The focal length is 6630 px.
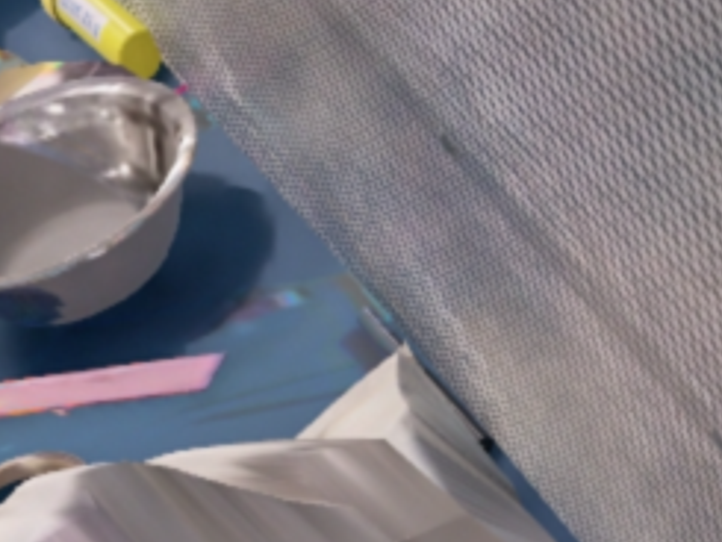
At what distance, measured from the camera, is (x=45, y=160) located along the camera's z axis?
3220mm

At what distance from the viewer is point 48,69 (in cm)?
327.9

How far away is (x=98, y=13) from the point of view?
3316 millimetres

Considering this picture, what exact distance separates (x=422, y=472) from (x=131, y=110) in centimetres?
50.4

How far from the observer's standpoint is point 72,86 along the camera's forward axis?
3.213 metres

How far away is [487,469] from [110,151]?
45.4cm

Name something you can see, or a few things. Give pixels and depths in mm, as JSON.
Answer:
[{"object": "steel bowl", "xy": [72, 181], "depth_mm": 3220}]

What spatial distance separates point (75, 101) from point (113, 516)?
550mm

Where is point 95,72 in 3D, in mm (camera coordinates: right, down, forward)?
(-130, -98, 3255)

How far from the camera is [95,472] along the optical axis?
8.873 feet

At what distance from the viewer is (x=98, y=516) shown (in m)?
2.685

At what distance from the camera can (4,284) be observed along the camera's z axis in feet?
10.127

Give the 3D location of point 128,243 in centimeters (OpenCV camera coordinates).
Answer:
(-10.9, -1.3, 310.2)

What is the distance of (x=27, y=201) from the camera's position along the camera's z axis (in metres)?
3.220
